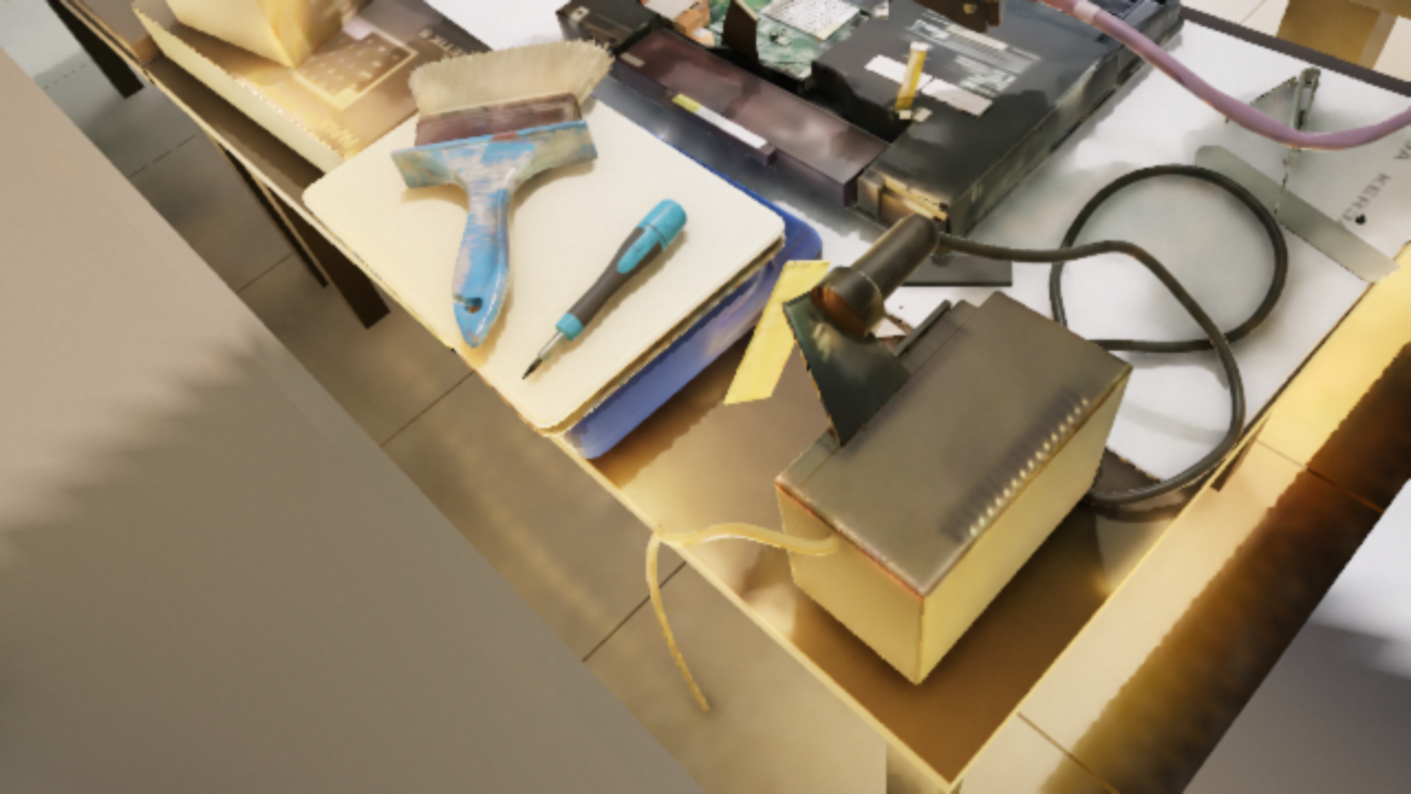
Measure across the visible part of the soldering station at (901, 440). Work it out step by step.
Physical size ≈ 13.7 cm
Endpoints: (813, 599), (975, 307)
Size in the image = √((975 - 813)² + (599 - 307)²) = 334 px
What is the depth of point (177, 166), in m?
1.184
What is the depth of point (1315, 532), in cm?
70.9
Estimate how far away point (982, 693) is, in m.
0.393
